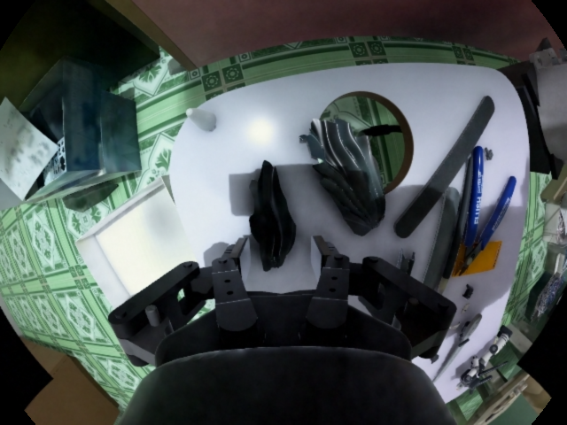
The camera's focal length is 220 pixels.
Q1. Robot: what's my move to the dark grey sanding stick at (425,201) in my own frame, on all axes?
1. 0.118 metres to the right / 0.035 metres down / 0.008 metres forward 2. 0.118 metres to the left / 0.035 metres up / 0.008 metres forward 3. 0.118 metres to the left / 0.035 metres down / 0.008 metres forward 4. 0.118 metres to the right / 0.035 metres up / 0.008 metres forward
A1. 4

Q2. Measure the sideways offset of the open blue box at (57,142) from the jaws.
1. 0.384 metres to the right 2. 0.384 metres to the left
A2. 2

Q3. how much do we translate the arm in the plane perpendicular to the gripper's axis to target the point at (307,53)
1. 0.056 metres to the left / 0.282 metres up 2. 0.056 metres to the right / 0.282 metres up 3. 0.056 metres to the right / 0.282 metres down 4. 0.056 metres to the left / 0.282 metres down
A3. 2

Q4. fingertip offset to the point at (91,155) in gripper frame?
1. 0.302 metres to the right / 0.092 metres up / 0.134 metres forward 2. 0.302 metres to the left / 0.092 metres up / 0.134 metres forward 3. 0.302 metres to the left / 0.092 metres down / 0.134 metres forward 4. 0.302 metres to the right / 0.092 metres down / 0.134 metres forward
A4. 2

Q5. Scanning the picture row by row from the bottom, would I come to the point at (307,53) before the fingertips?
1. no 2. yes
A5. 1

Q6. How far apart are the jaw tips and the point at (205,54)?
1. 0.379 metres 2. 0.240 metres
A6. 1

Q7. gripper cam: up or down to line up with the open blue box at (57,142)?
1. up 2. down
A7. 1

